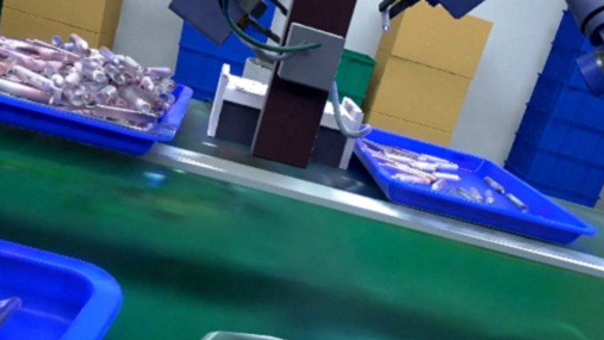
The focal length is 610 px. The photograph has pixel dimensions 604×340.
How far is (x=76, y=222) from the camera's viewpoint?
0.42 m

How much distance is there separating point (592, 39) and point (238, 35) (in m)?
0.66

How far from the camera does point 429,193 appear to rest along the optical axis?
2.080ft

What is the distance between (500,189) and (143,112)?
53.3 cm

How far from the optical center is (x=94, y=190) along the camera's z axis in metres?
0.49

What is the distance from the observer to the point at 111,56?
67.6cm

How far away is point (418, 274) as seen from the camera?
0.51 metres

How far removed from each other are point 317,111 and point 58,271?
0.45 m

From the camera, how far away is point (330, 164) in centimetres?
77.3

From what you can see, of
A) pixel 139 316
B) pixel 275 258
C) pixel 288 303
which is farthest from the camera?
pixel 275 258

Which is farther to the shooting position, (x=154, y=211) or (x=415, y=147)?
(x=415, y=147)

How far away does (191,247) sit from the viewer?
1.434 feet

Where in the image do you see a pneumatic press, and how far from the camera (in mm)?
(313,4), 671 mm

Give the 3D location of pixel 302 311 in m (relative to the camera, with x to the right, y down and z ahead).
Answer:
(0.000, 0.092, 0.393)

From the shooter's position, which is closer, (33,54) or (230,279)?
(230,279)

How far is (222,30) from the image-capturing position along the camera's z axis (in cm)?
82.5

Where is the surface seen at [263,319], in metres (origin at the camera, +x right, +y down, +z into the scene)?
(-0.023, 0.091, 0.371)

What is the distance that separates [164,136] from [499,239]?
0.36 metres

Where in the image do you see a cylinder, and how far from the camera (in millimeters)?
[23,47], 634 millimeters
